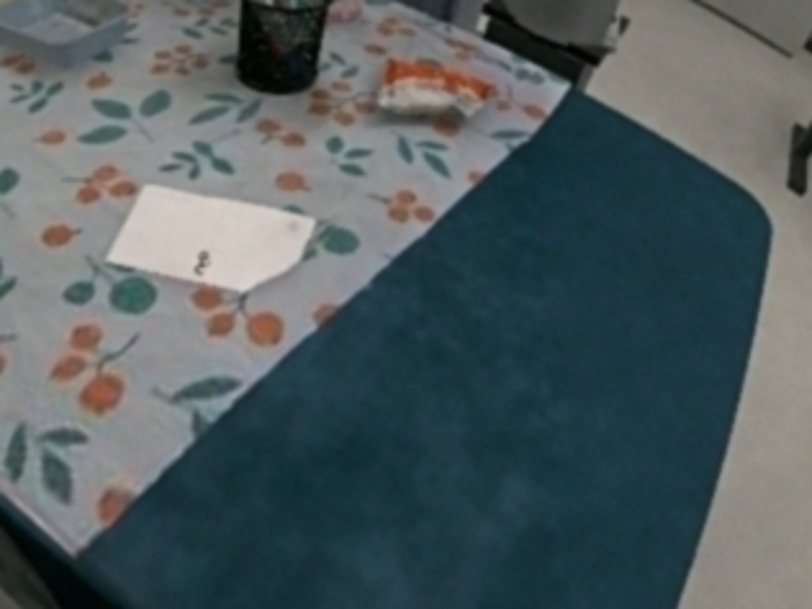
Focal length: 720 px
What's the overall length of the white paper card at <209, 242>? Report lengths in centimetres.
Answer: 14.0 cm
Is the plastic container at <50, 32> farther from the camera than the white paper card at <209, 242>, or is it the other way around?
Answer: the plastic container
